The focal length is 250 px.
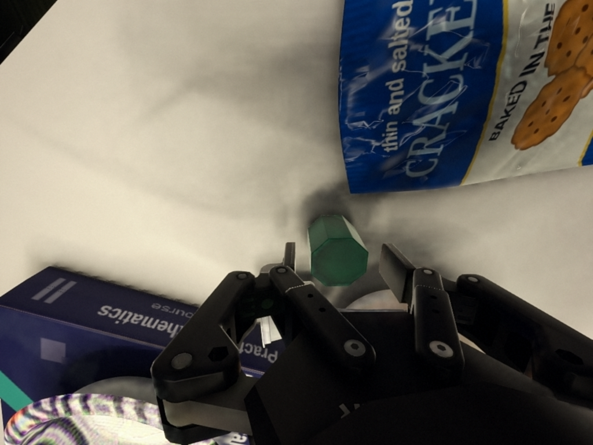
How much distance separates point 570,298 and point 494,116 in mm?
216

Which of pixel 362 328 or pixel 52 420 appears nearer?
pixel 362 328

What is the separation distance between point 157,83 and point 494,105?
7.63 inches

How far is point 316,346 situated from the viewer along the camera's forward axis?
79mm

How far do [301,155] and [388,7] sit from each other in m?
0.088

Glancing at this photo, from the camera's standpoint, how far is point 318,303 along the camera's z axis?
8.9cm

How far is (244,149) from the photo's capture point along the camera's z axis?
0.557ft

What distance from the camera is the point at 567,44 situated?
11.4 cm

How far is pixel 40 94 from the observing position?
155mm

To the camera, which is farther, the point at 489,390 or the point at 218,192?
the point at 218,192

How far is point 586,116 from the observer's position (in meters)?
0.145

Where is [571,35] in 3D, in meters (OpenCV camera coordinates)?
(0.125, -0.085, 0.112)

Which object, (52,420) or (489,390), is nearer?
(489,390)

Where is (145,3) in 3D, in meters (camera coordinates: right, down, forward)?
(-0.084, -0.122, 0.137)

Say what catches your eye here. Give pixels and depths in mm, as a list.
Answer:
- green octagonal block (347,254): 159 mm

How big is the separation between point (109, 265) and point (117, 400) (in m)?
0.103

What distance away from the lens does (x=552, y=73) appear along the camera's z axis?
0.121m

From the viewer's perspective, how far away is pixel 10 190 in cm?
18.0
